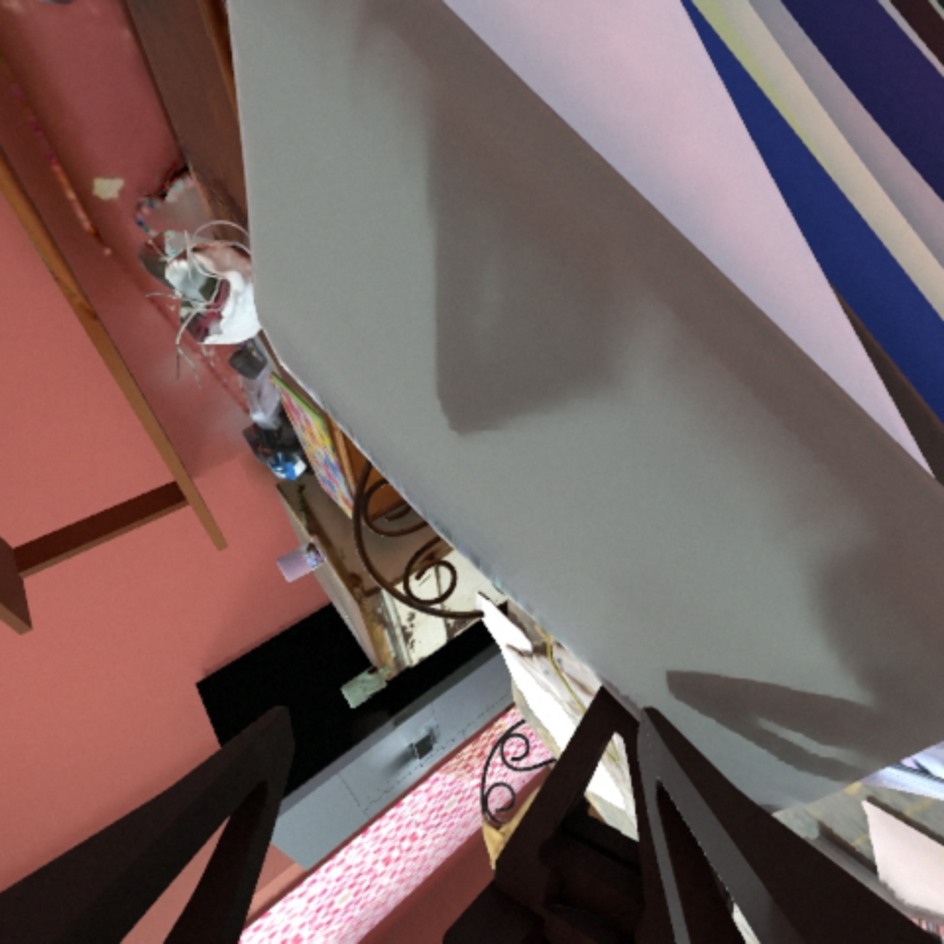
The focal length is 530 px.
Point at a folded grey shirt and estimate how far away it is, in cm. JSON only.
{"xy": [848, 596], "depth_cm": 6.2}
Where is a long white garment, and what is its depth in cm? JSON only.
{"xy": [543, 667], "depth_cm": 81.0}
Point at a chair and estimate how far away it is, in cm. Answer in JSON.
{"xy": [360, 510], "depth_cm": 79.6}
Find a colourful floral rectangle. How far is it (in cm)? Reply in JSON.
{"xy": [303, 427], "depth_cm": 124.4}
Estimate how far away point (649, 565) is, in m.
0.10
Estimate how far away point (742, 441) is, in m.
0.06
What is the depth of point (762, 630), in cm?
8.1
